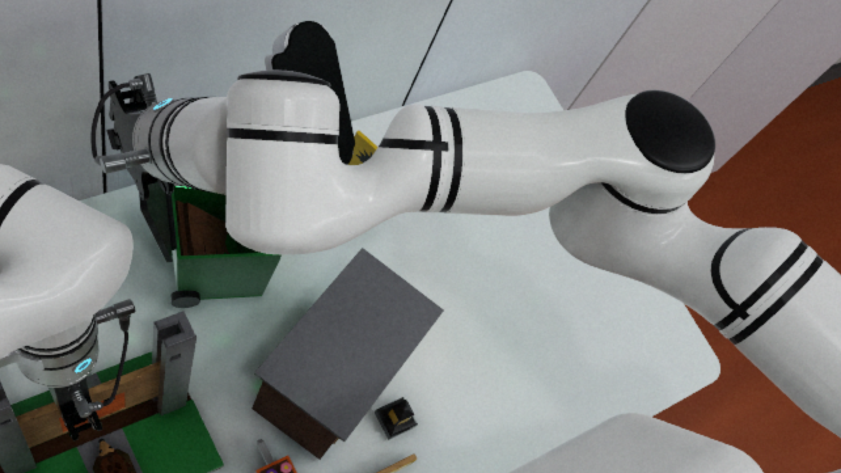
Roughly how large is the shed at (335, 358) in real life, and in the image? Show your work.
Real size ~ 20.1 cm
Edges: (281, 430), (399, 276)
Size in the image = sqrt((399 - 281)**2 + (430 - 276)**2) = 194 px
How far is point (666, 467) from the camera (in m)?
0.362
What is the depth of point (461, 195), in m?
0.473
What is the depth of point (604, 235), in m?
0.530
